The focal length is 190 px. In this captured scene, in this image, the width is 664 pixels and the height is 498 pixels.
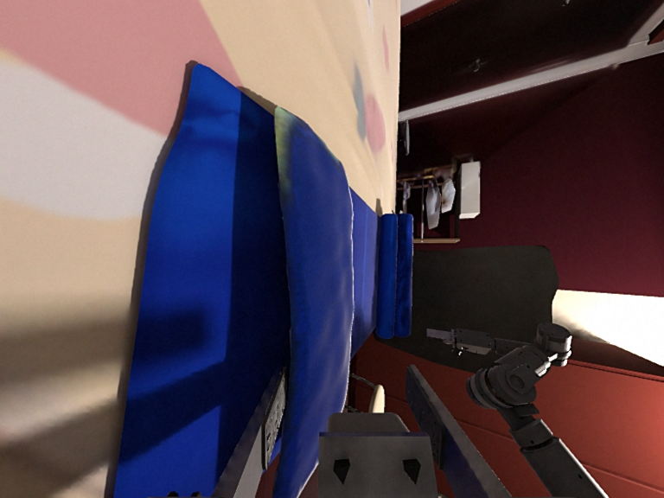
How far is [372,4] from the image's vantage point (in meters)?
0.452

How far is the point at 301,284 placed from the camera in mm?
135

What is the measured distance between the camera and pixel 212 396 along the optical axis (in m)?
0.116

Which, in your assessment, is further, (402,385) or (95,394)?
(402,385)

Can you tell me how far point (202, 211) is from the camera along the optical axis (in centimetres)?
10.9

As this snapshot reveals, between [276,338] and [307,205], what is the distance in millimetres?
116

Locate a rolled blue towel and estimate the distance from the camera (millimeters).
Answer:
(386, 326), 473 millimeters

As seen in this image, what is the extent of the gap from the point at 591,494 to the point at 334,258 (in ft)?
1.876

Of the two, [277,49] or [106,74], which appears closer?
[106,74]

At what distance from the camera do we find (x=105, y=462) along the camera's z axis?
0.264 feet

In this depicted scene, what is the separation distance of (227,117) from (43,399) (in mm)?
151

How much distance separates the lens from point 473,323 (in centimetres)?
76.6

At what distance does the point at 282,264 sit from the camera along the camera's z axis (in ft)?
0.559

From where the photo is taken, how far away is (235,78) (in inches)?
5.17

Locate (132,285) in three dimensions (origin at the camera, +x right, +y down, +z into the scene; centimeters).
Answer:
(-9.1, 1.7, 8.7)

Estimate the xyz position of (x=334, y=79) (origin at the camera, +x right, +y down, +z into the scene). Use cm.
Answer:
(0.3, -23.2, 26.3)

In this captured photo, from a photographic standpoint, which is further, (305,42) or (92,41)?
(305,42)
